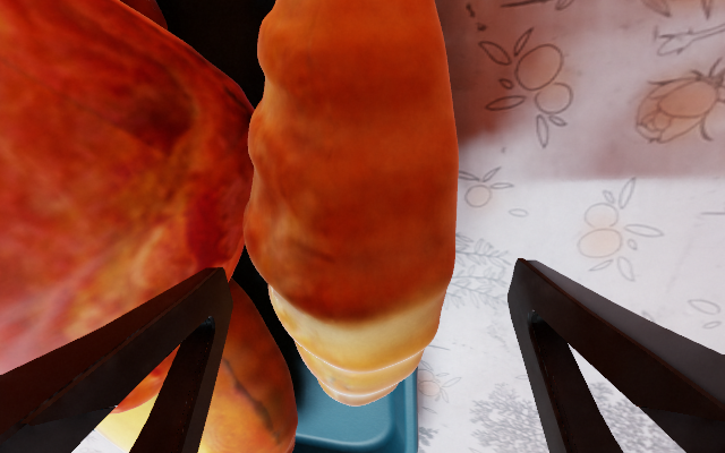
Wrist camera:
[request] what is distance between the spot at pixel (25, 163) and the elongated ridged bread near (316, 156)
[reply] 6.6 cm
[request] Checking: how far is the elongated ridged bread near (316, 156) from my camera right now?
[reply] 7.1 cm
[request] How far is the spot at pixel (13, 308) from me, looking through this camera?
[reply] 8.9 cm
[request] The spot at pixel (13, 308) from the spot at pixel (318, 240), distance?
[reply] 7.8 cm
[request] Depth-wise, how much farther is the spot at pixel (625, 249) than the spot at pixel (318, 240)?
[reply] 5.2 cm
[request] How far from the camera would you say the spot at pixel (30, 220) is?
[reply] 8.5 cm
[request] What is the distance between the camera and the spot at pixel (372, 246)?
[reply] 7.2 cm
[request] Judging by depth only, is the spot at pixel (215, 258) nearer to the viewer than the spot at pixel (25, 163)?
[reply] No
